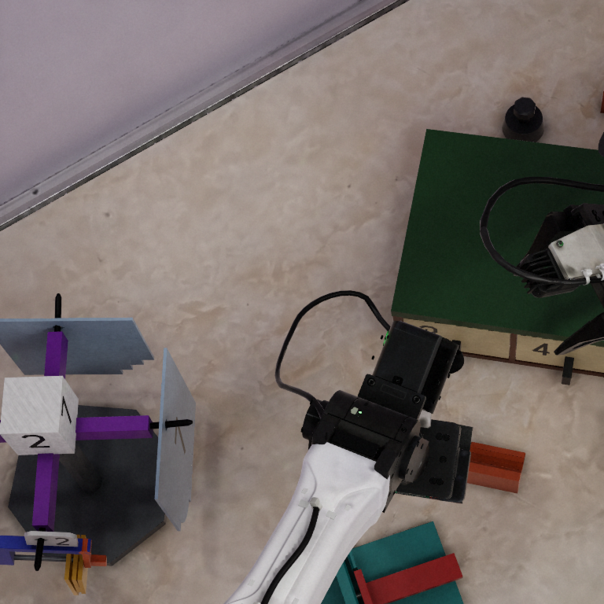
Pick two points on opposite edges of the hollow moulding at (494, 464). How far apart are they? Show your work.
True size ≈ 4.1 cm
Endpoints: (490, 487), (498, 447)
Apparent size = √((498 − 490)² + (487 − 447)²) = 41 px
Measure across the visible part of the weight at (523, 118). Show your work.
True size ≈ 4.1 cm
Endpoints: (504, 116), (543, 121)
Apparent size = √((543 − 504)² + (121 − 116)²) = 39 px
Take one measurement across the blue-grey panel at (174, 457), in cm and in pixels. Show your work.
True size ≈ 14.3 cm
Endpoints: (171, 522), (180, 373)
Apparent size = √((180 − 171)² + (522 − 373)²) = 149 px
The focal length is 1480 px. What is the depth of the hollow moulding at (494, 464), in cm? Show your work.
Distance = focal length × true size / apparent size = 1480 × 4.1 / 41 = 148.0 cm
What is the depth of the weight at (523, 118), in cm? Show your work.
Distance = focal length × true size / apparent size = 1480 × 4.1 / 39 = 155.6 cm
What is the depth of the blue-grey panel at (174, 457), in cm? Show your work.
Distance = focal length × true size / apparent size = 1480 × 14.3 / 149 = 142.0 cm
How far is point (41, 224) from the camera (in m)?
1.623
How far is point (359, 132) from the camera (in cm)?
162.9
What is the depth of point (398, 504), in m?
1.451
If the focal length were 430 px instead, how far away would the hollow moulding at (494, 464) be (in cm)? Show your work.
Distance = focal length × true size / apparent size = 430 × 4.1 / 41 = 43.0 cm
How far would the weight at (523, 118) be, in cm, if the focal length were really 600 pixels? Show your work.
Distance = focal length × true size / apparent size = 600 × 4.1 / 39 = 63.1 cm
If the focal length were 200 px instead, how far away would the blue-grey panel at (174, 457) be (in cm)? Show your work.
Distance = focal length × true size / apparent size = 200 × 14.3 / 149 = 19.2 cm
